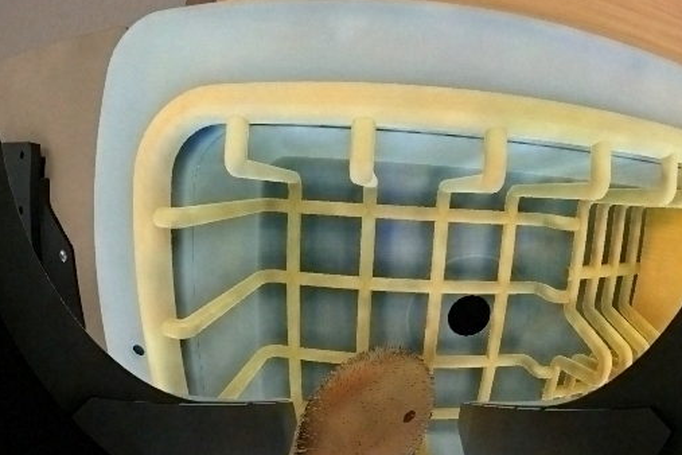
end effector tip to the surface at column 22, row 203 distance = 10.7 inches
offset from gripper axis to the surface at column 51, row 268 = Left by 9.5 inches, up by 0.3 inches
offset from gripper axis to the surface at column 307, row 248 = Left by 1.0 inches, up by 1.9 inches
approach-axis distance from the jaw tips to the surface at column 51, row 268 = 2.9 inches
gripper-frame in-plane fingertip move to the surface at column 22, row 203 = Left by 10.2 inches, up by 2.2 inches
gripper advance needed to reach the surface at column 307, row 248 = 1.3 inches
